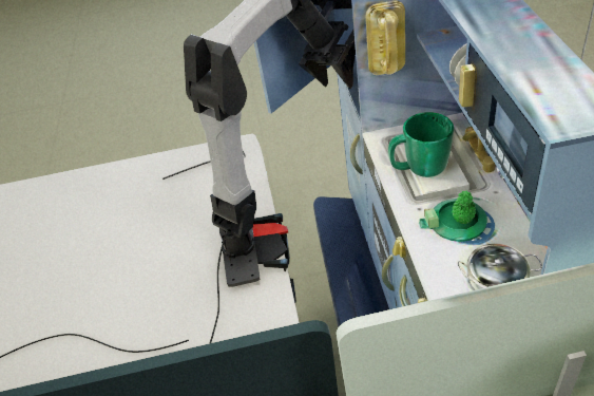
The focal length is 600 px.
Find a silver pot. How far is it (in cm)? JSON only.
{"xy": [471, 279], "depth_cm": 99.0}
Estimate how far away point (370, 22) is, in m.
1.12
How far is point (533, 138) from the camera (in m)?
0.75
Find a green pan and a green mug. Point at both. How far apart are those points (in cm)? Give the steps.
Green pan: pixel (444, 225), depth ~ 108.1 cm
Green mug: pixel (427, 149), depth ~ 113.5 cm
Gap across the image ~ 14.5 cm
Depth gap = 113.5 - 108.1 = 5.4 cm
Total distance = sqrt(gap across the image**2 + depth gap**2) = sqrt(14.5**2 + 5.4**2) = 15.5 cm
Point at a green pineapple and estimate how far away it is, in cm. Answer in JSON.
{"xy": [463, 215], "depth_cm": 106.8}
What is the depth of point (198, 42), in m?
1.01
